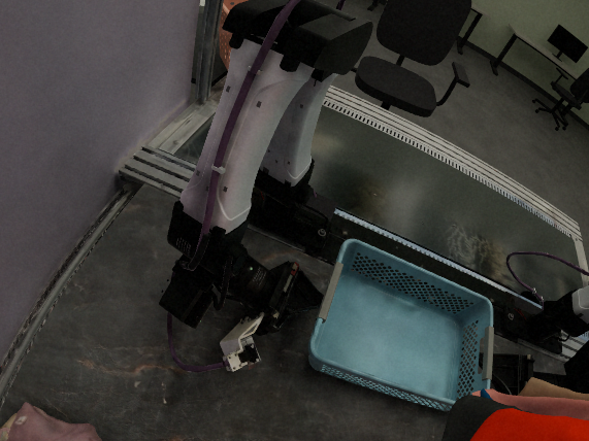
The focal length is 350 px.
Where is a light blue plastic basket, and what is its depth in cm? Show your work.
Pixel: (405, 353)
Edge pixels: (388, 395), (430, 272)
Size in pixels = sqrt((430 - 388)^2 + (395 - 272)^2) = 130 px
True size ≈ 21.9 cm
Distance = focal length * true size / size in pixels = 350 * 21.9 / 130 = 59.0 cm
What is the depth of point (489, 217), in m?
0.866
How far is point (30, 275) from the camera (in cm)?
42.3
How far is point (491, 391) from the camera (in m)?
0.371
